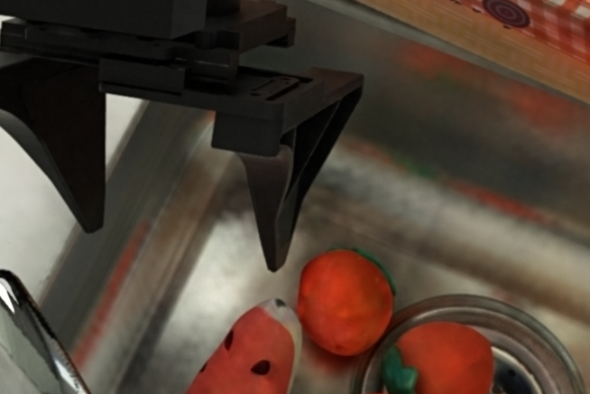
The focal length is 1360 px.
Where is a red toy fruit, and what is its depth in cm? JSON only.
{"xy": [349, 309], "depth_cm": 67.1}
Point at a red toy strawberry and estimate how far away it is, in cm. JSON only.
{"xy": [432, 379], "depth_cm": 66.4}
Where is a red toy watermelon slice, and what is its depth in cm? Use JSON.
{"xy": [246, 382], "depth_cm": 65.4}
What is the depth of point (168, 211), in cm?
73.4
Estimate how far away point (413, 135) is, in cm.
69.9
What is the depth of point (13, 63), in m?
0.472
